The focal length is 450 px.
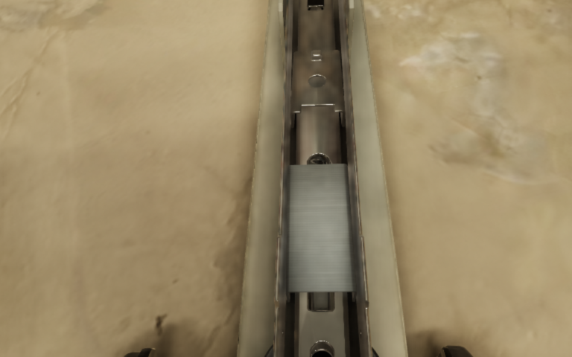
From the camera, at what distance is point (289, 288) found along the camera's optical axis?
0.267 feet

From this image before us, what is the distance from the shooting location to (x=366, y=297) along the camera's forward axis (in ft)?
0.240

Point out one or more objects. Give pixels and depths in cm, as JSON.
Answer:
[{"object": "staples", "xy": [325, 213], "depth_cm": 8.9}]

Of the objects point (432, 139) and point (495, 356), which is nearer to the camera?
point (495, 356)

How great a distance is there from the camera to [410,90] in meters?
0.139

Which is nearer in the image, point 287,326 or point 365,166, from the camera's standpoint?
point 287,326

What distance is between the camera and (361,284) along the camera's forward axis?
0.077 metres

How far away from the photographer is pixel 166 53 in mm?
154

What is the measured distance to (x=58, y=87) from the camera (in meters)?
0.150

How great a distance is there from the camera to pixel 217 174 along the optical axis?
0.129m

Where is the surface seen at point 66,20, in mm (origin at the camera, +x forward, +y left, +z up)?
(166, 81, 59)

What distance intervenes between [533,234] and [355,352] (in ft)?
0.204

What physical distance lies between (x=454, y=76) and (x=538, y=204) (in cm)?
4.7

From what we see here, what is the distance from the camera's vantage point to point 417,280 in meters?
0.110

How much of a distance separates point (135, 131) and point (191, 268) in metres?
0.049

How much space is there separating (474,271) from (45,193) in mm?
119

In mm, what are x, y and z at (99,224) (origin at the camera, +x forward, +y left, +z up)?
(124, 51, -13)

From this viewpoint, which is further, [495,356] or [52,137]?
[52,137]
